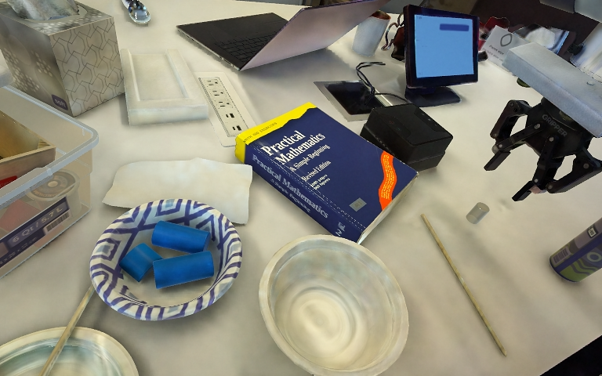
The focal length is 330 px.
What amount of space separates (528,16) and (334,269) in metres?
1.475

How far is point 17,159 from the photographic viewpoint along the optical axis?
343 millimetres

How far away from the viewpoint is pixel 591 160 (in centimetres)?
38.7

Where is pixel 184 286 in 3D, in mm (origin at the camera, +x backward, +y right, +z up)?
(-367, -129, -109)

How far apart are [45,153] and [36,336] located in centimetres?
19.5

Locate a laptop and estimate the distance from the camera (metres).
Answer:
(278, 37), 0.638 metres

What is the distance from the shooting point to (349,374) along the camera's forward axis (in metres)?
0.284

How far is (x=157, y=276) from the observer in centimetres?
34.0

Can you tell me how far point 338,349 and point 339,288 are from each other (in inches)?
2.73

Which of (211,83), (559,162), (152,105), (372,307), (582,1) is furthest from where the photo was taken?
(211,83)

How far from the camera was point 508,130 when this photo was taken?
0.490 metres

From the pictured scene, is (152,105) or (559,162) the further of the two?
(152,105)

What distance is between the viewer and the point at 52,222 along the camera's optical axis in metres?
0.355

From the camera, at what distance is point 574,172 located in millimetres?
397

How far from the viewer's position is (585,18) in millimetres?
1155

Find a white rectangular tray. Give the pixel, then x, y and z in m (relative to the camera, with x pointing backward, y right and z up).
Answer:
(156, 88), at (-0.594, -0.260, 0.180)

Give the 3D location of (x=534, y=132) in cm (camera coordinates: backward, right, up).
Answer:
(-43.2, 30.6, 7.2)

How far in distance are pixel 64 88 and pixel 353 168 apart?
443mm

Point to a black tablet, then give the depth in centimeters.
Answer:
(444, 52), 80.3 centimeters

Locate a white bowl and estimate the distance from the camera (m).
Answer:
(349, 312), 0.384 m

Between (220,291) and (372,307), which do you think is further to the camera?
(372,307)
